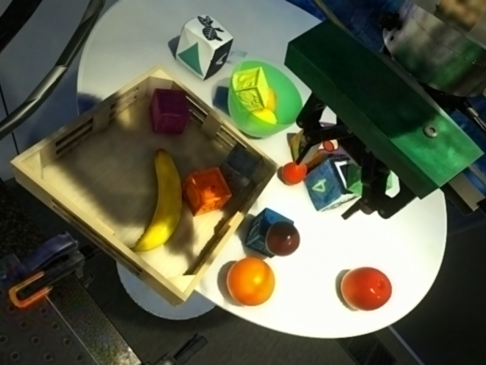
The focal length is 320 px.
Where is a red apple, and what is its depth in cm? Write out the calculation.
Location: (369, 283)
Edge pixels: (366, 266), (366, 310)
Size in the image = 310 - 266 = 44 px
Real size ≈ 7.4 cm
Distance from the camera = focal length · real size / size in the image = 320 · 7.4 / 44 = 53.8 cm
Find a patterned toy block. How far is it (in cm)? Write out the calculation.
Location: (213, 45)
Edge pixels: (186, 69), (226, 29)
Size in the image = √((226 - 186)² + (69 - 29)²) = 57 px
Real size ≈ 10.8 cm
Distance from the camera = focal length · real size / size in the image = 320 · 10.8 / 57 = 60.6 cm
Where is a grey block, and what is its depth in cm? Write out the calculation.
Location: (238, 172)
Edge pixels: (224, 160), (251, 179)
Size in the image = √((251 - 224)² + (179 - 160)²) = 33 px
Real size ≈ 5.4 cm
Distance from the camera = focal length · real size / size in the image = 320 · 5.4 / 33 = 52.4 cm
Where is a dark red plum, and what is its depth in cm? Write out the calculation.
Location: (283, 237)
Edge pixels: (283, 220), (283, 256)
Size in the image = 256 - 220 = 36 px
Real size ≈ 5.3 cm
Distance from the camera = focal length · real size / size in the image = 320 · 5.3 / 36 = 47.1 cm
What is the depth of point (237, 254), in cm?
52.9
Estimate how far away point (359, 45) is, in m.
0.210
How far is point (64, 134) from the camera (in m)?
0.443
